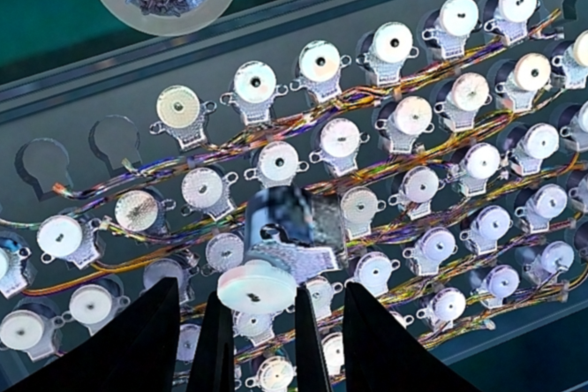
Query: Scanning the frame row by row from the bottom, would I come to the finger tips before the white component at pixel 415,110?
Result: yep
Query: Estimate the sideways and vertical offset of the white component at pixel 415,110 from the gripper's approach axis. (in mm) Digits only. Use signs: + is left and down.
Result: (-81, 26)
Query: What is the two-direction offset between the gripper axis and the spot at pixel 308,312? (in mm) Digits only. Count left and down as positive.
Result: (-12, 20)
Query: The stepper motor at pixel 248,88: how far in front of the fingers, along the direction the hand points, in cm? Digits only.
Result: 16.8
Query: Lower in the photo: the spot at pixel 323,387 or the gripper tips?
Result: the spot at pixel 323,387
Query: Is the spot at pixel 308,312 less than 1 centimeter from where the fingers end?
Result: nope
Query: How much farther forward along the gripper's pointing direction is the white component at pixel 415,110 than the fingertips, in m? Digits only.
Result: 0.186
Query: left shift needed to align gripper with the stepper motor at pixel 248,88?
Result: yep
